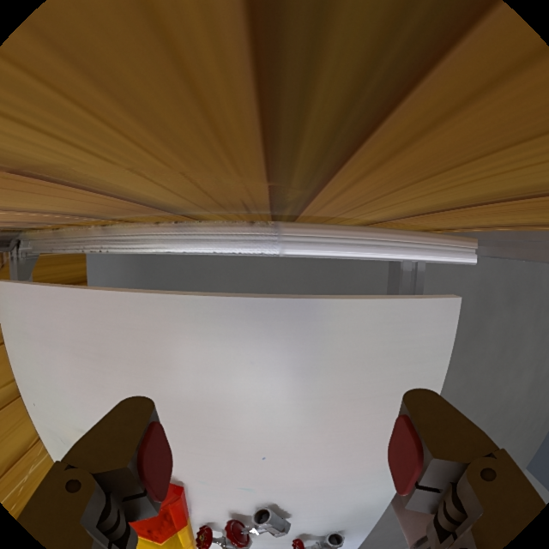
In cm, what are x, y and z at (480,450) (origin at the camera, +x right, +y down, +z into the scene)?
(6.8, 5.8, 4.5)

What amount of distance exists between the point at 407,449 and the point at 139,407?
109 millimetres

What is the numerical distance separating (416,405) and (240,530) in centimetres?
44.6

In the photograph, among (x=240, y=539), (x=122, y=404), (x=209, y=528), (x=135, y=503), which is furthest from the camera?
(x=209, y=528)

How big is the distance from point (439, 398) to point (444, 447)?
0.031m

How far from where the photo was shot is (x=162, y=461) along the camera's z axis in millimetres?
73

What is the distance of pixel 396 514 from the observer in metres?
0.289

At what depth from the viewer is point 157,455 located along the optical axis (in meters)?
0.070

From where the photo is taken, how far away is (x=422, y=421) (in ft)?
0.229

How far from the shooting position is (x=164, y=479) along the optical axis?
0.068 meters

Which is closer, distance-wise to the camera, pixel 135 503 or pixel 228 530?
pixel 135 503

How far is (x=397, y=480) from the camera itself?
66 millimetres

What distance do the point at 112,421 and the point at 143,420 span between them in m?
0.014

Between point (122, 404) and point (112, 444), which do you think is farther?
point (122, 404)

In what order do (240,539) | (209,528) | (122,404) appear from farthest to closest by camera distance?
1. (209,528)
2. (240,539)
3. (122,404)

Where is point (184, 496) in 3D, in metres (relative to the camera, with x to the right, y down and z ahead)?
(-0.150, 0.372, 0.273)

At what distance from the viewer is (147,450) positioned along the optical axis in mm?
63

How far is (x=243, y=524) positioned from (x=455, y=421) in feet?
1.557

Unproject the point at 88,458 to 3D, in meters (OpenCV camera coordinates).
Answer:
(-0.062, 0.062, 0.049)

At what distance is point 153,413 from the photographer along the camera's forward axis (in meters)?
0.083

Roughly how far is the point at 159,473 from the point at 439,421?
0.110 meters

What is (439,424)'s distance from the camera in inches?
2.58

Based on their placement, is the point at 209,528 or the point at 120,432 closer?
the point at 120,432
